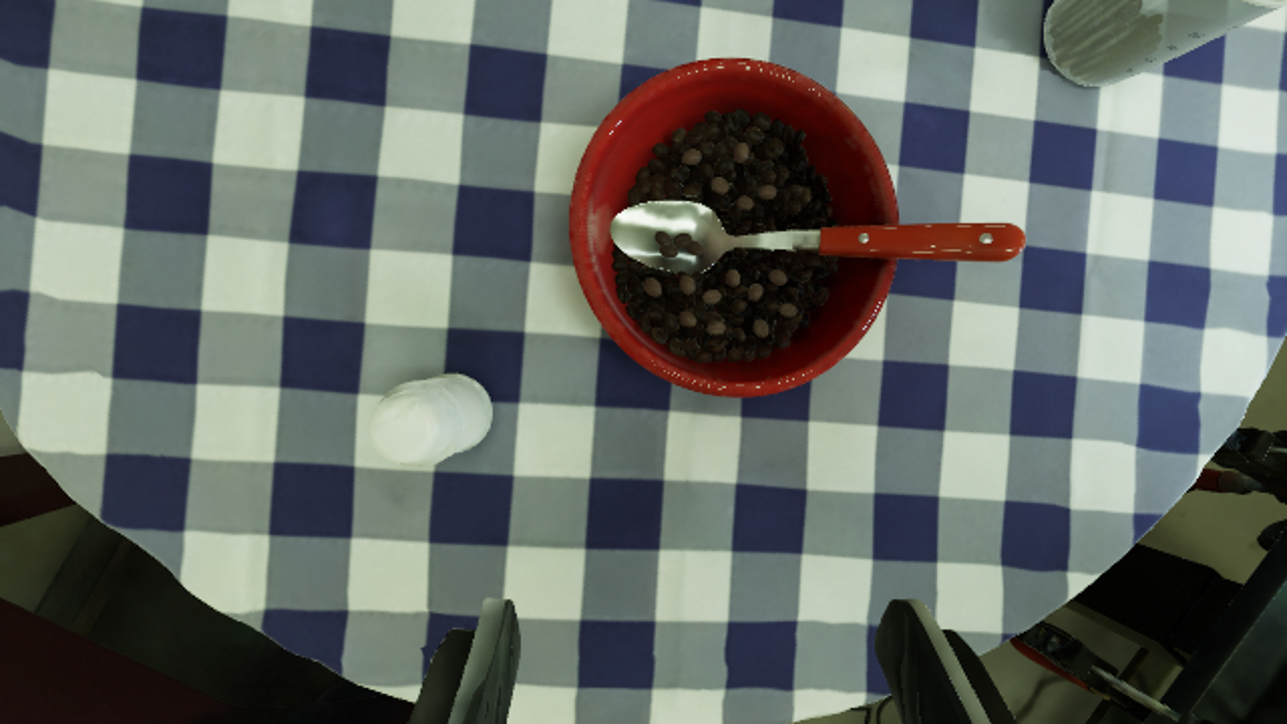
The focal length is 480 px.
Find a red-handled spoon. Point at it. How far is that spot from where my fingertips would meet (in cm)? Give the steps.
Where the fingertips would meet: pixel (693, 570), depth ≈ 12.6 cm
Red-handled spoon: pixel (684, 218), depth ≈ 27.0 cm
Forward = object depth - fingertip depth = 27.0 - 12.6 = 14.4 cm
Right of the fingertips ≈ 1.0 cm
Down from the fingertips ≈ -13.4 cm
Total distance = sqrt(forward^2 + right^2 + down^2) = sqrt(14.4^2 + 1.0^2 + (-13.4)^2) = 19.7 cm
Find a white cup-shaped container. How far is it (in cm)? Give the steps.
Pixel: (409, 413)
Edge pixels: (413, 382), (446, 457)
Size in pixels = sqrt((446 - 413)^2 + (457 - 382)^2) = 82 px
Actual size ≈ 3.8 cm
Depth = focal length * actual size / size in pixels = 480 * 3.8 / 82 = 22.2 cm
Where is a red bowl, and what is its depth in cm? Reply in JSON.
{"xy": [849, 300], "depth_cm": 25.3}
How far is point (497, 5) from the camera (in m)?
0.28
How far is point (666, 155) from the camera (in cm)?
26.7
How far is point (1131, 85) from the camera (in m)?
0.31
